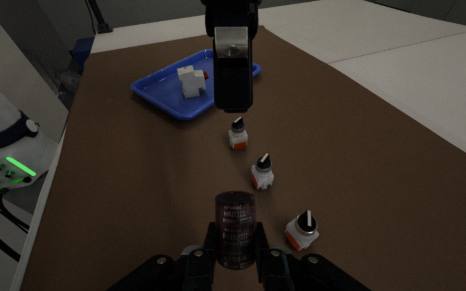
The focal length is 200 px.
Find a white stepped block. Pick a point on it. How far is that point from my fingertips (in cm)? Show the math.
Where the fingertips would meet: at (235, 234), depth ≈ 15.5 cm
White stepped block: at (188, 79), depth ≈ 53.5 cm
Ahead = object depth − fingertip depth = 53.5 − 15.5 = 38.0 cm
Right of the fingertips ≈ -12.1 cm
Down from the fingertips ≈ -24.6 cm
Distance = √(ahead² + right² + down²) = √(38.0² + (-12.1)² + (-24.6)²) = 46.9 cm
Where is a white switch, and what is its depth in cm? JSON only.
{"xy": [305, 232], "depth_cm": 25.7}
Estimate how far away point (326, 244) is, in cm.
30.2
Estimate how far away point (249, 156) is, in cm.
42.3
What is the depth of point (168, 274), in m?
0.100
